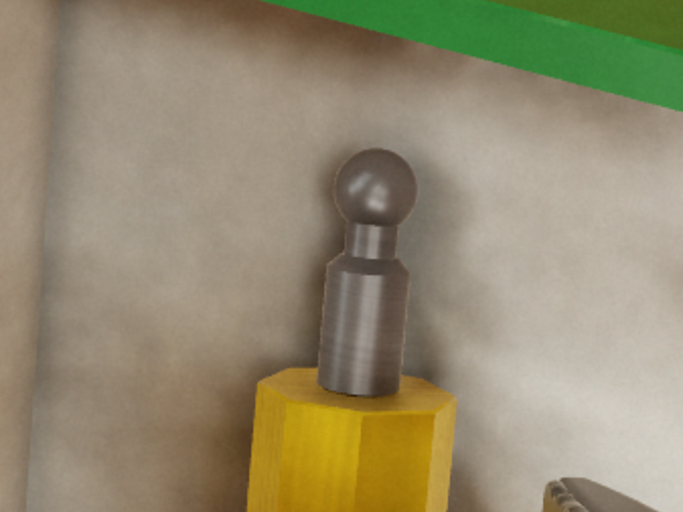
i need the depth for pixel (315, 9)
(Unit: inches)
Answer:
4.0 inches
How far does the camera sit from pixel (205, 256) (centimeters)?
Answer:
17.0 centimeters
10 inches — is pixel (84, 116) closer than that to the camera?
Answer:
yep
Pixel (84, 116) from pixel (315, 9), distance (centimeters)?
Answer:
7.4 centimeters
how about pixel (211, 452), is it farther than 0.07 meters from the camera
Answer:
yep
